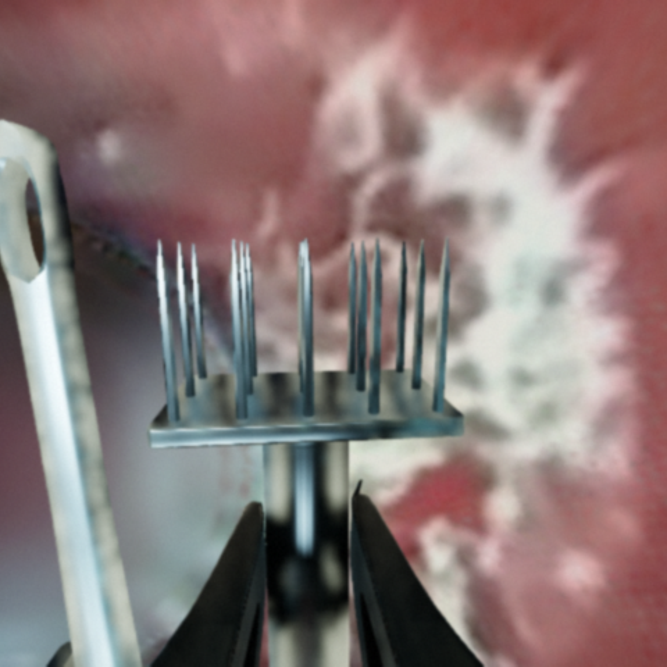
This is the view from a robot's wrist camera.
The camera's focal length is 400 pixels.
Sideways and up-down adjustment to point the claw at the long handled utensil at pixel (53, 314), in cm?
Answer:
7.8 to the left and 3.2 up
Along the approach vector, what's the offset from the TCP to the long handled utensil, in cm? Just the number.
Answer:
4.8
